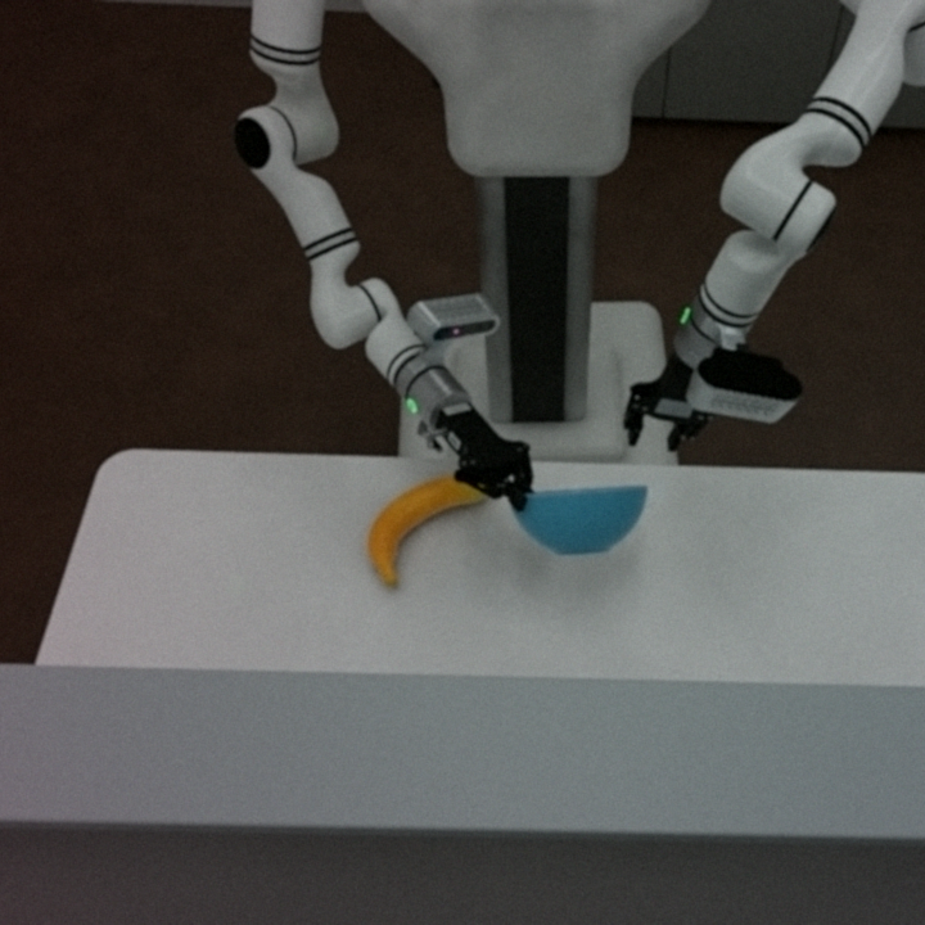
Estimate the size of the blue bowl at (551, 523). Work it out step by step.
Actual size ≈ 12.4 cm
Edge pixels: (519, 525), (639, 518)
Apparent size = √((639 − 519)² + (525 − 518)²) = 120 px
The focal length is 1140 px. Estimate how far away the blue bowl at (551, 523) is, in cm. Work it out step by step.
Distance = focal length × actual size / apparent size = 1140 × 12.4 / 120 = 117.8 cm
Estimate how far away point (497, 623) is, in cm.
131.0
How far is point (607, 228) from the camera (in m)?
2.791
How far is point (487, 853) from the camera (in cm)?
54.8
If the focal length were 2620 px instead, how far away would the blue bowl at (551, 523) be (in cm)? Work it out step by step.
Distance = focal length × actual size / apparent size = 2620 × 12.4 / 120 = 270.7 cm
